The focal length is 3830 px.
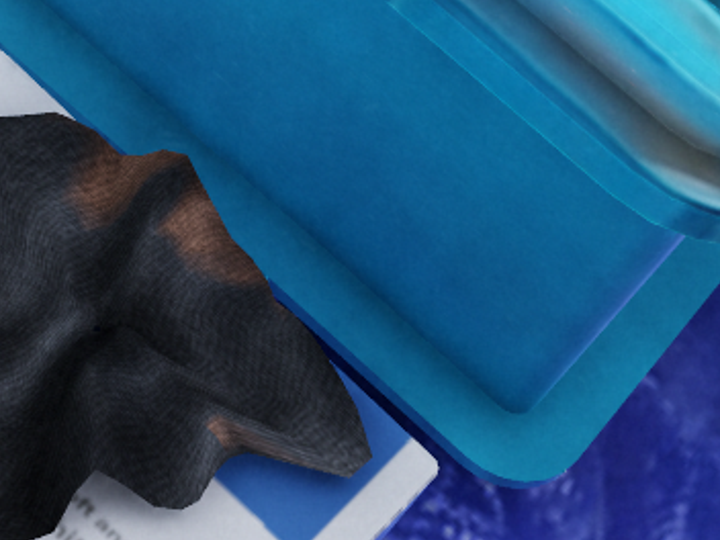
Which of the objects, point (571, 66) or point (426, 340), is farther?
point (426, 340)

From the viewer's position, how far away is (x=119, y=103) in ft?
3.01

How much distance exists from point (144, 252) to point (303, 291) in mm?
124

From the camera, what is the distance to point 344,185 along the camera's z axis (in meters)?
0.88

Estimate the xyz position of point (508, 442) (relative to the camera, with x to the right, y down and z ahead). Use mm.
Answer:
(35, 41, 911)

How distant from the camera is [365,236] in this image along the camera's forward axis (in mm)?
896

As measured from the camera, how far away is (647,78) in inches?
29.08

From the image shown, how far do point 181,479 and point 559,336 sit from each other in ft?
0.38

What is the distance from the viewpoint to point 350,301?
0.91 metres

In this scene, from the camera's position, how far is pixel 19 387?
792 millimetres

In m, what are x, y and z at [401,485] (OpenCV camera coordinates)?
(0.009, 0.046, 0.815)

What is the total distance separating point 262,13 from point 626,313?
0.14 meters

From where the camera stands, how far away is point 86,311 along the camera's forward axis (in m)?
0.80

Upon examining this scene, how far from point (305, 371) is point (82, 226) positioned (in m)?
0.06

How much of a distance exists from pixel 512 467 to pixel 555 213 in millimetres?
104

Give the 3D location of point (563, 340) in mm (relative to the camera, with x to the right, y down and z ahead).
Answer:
(46, 16, 868)

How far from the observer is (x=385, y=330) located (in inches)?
35.96

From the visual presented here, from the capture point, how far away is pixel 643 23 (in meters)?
0.72

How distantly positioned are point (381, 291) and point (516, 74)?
0.570 feet
